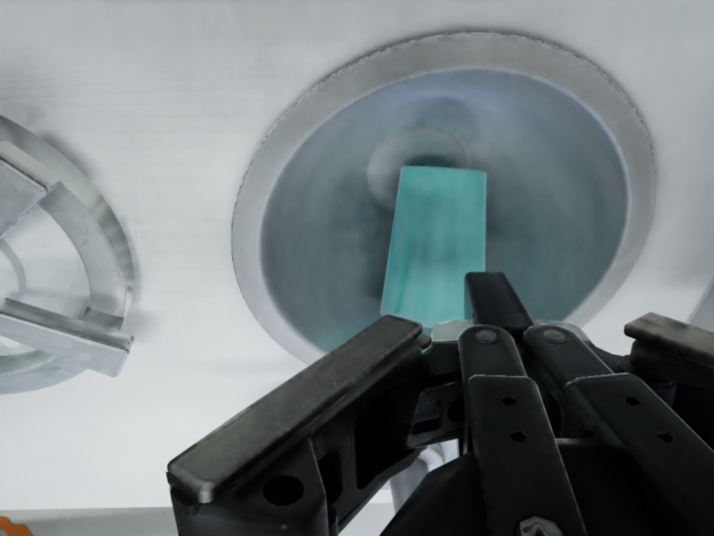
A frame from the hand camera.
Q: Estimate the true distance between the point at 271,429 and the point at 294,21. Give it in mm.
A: 128 millimeters
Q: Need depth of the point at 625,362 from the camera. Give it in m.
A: 0.120 meters
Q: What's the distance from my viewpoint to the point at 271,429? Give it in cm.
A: 8.9 centimeters
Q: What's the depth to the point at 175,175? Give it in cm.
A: 19.8 centimeters
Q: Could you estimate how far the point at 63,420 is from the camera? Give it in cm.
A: 27.3 centimeters
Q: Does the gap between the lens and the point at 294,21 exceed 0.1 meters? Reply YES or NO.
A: YES
